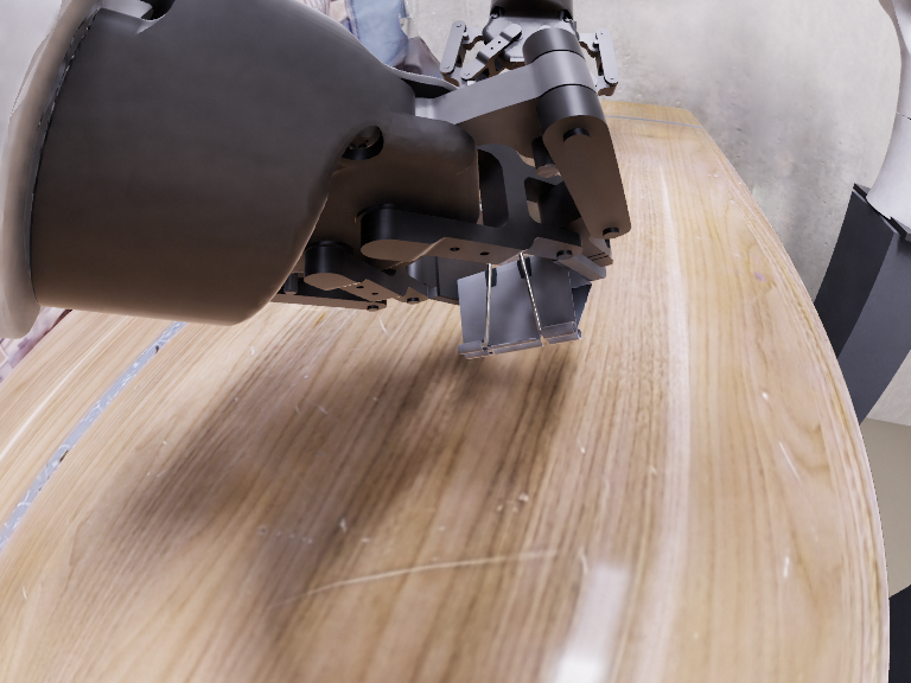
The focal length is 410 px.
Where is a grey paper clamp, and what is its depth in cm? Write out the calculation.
Location: (501, 299)
Opposite edges: (460, 312), (590, 290)
Span in pixels = √((590 - 460)² + (312 - 290)²) = 132 px
Actual span ≈ 5.4 cm
Depth = focal length × actual span / span in pixels = 410 × 5.4 / 132 = 16.8 cm
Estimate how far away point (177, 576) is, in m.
0.13
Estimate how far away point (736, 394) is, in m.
0.17
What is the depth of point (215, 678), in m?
0.10
